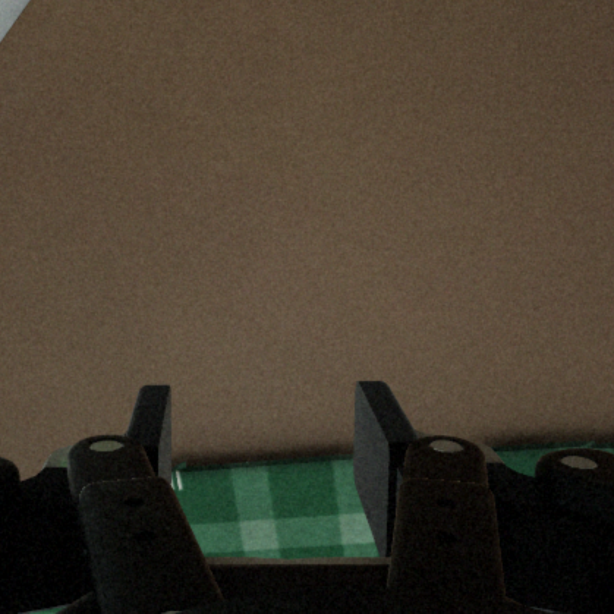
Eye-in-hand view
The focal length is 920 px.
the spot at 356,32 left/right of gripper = Right
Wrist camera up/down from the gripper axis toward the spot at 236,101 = Up
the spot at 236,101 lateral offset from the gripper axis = Left: 0.003 m
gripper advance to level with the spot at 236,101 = 0.152 m
